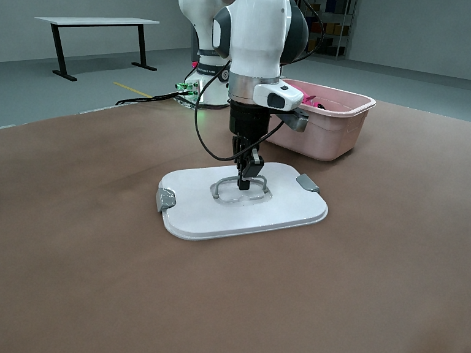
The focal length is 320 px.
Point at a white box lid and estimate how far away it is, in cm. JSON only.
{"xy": [187, 203], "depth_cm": 62.3}
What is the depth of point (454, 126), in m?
1.179
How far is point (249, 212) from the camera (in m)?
0.611
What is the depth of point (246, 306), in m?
0.439
